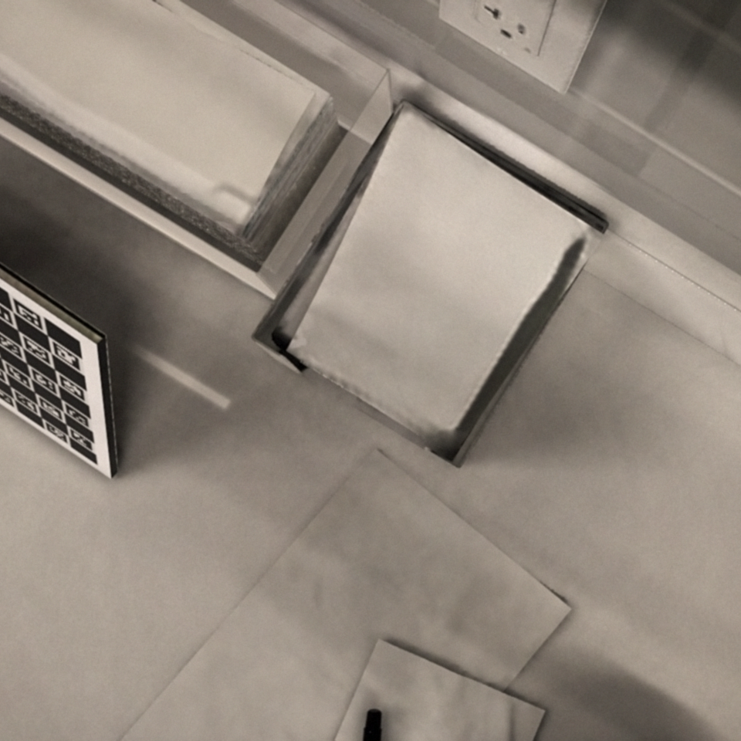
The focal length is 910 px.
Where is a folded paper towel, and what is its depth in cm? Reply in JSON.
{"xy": [162, 112], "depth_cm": 49.1}
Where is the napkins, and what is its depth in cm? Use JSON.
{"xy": [403, 328], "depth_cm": 53.4}
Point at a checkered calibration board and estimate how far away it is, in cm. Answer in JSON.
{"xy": [74, 386], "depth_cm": 49.0}
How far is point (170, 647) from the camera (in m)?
0.598
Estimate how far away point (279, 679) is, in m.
0.601
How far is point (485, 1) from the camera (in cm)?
38.9
